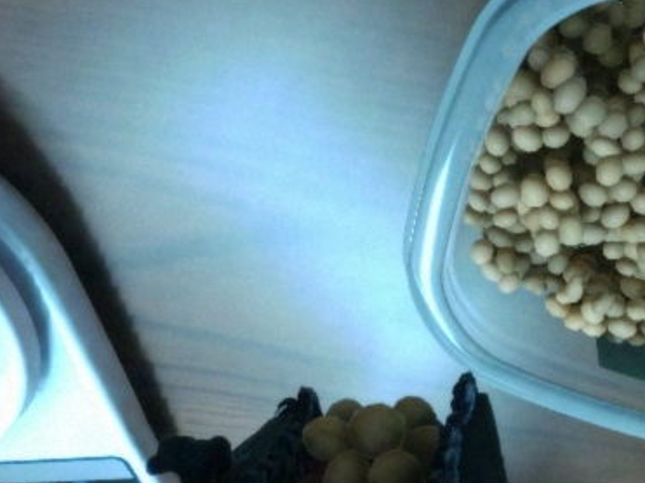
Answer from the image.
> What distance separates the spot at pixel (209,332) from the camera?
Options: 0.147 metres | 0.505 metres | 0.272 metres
0.272 metres
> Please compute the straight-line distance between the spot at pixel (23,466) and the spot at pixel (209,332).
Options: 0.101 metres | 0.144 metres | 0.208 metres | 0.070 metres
0.101 metres
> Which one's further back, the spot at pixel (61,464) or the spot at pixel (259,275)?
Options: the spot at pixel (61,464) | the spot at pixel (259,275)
the spot at pixel (61,464)
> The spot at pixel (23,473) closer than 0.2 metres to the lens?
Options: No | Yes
No
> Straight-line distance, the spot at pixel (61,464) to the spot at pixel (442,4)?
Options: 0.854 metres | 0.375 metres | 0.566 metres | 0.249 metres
0.249 metres
